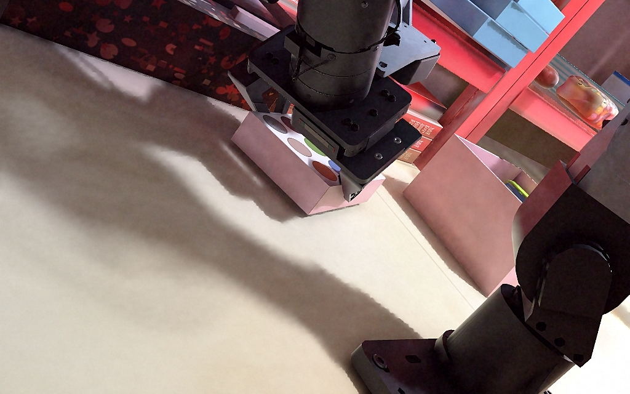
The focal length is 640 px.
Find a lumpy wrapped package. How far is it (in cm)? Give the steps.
Location: (592, 109)
Opposite edges: (576, 114), (597, 88)
Span in pixels = sqrt((597 - 576)^2 + (114 - 88)^2) = 33 px
Physical span: about 4.9 cm
Depth = focal length * physical span / span in pixels = 640 * 4.9 / 33 = 95.0 cm
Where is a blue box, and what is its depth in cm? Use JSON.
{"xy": [471, 29], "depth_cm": 67.3}
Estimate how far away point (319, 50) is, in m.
0.39
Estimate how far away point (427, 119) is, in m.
0.77
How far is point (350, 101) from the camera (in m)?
0.42
